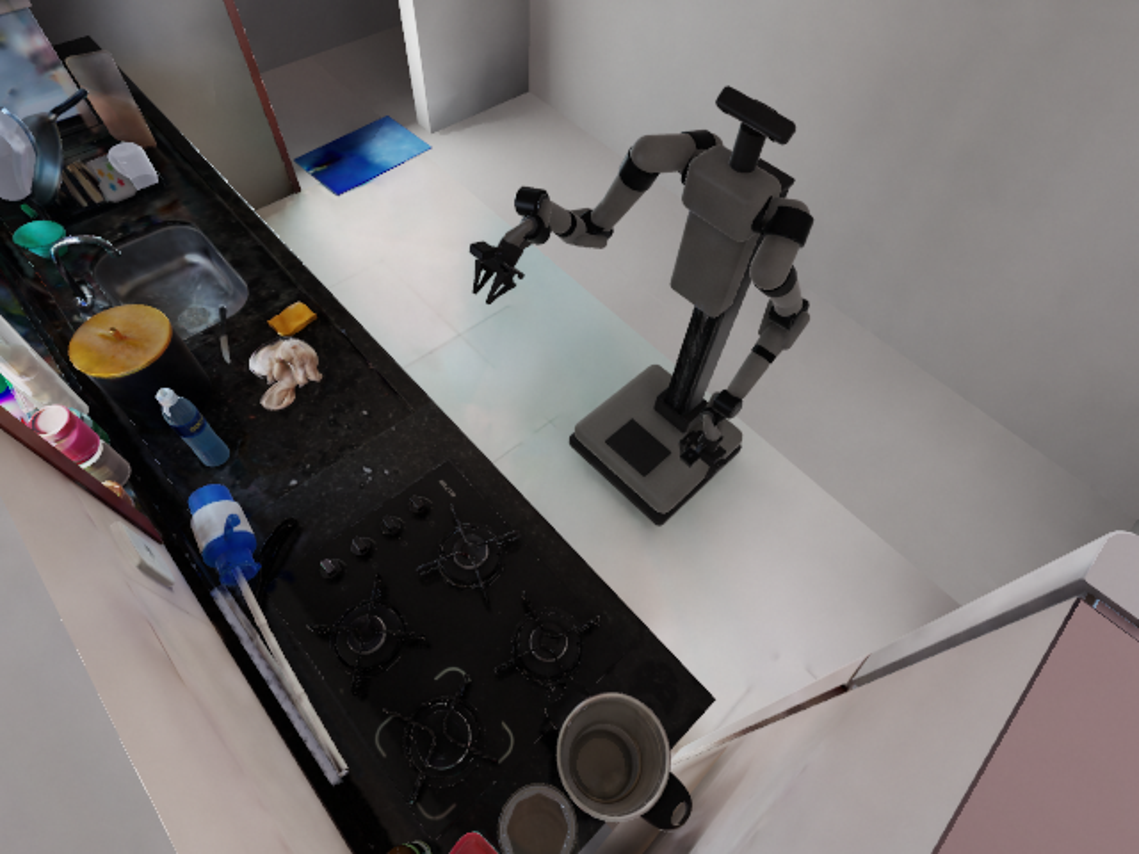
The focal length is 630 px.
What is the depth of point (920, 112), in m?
2.25
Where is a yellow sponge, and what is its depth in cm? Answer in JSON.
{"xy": [301, 312], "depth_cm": 163.5}
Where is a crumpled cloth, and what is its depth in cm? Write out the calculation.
Position in the image: (278, 358)
Endpoints: (276, 338), (294, 398)
Span in the image = √((294 − 276)² + (398 − 338)²) = 63 px
True span ≈ 15.3 cm
Distance from the camera = focal length × true span / span in the image = 630 × 15.3 / 63 = 153.0 cm
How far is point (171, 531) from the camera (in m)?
1.20
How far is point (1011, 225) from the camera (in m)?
2.23
